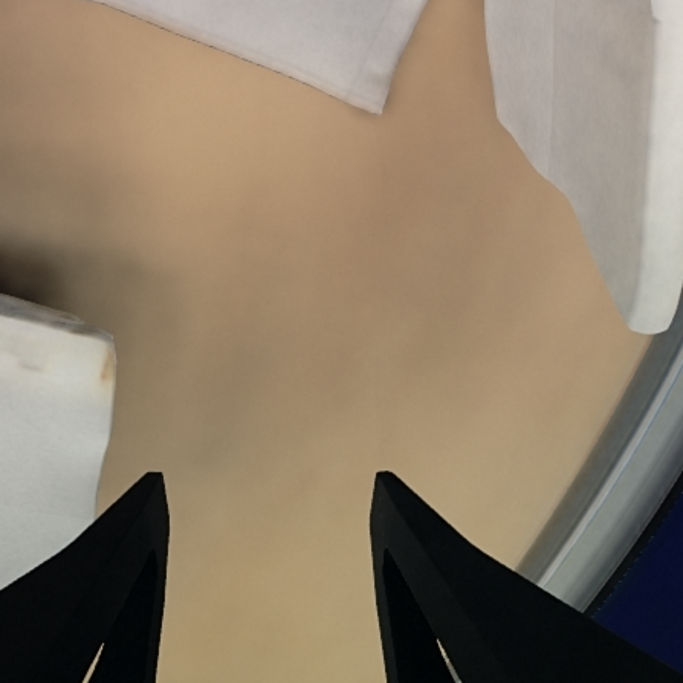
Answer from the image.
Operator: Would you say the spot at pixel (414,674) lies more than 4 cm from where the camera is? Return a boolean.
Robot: True
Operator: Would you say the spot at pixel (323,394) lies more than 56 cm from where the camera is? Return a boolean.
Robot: False
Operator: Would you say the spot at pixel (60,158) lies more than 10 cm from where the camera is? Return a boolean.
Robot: True
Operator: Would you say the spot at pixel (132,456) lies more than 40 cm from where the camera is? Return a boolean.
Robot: False
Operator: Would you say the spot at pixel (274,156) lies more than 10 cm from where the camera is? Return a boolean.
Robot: True
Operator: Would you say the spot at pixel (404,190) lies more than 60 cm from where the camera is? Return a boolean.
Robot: False
